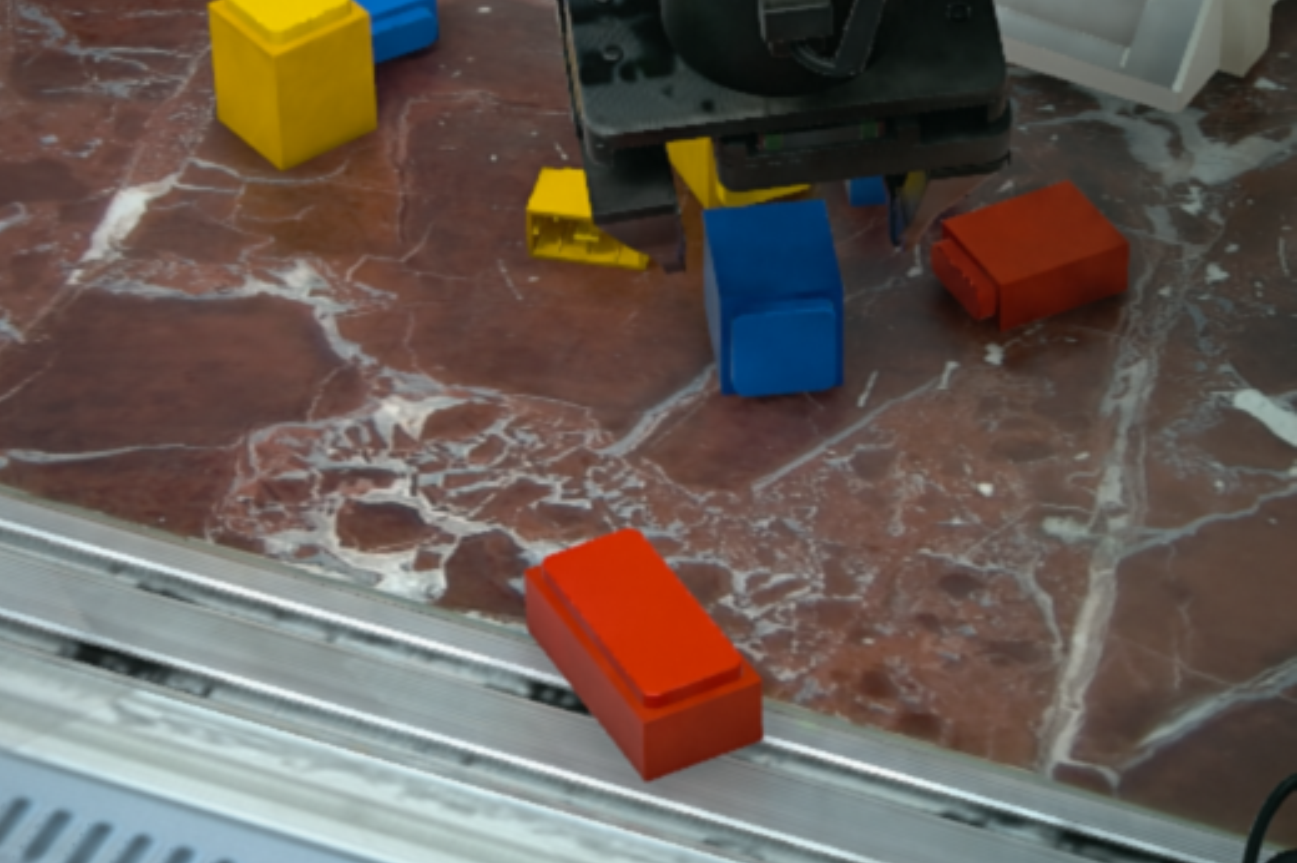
How wide does the hand have to open to take the red toy brick at (1031, 235)? Roughly is fine. Write numbers in words.
Answer: Five centimetres
Estimate the camera's range to the blue toy brick at (761, 335). Roughly is fine. Write numbers in words.
Answer: One hundred forty-six centimetres
